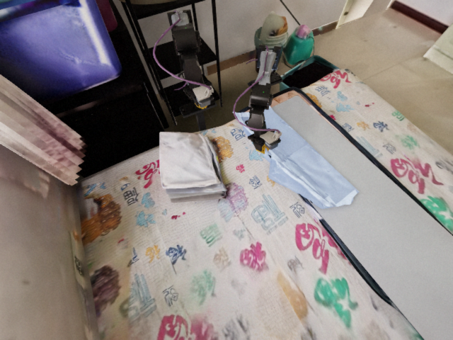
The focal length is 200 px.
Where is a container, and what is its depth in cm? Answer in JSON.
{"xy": [278, 30], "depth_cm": 160.6}
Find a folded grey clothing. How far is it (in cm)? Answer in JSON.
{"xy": [214, 197], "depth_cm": 87.7}
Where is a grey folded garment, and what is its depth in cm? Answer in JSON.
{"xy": [217, 188], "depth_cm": 85.2}
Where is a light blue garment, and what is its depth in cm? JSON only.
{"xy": [294, 168], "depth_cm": 90.6}
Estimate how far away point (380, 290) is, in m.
0.731
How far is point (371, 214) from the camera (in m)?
0.858
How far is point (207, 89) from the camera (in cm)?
68.4
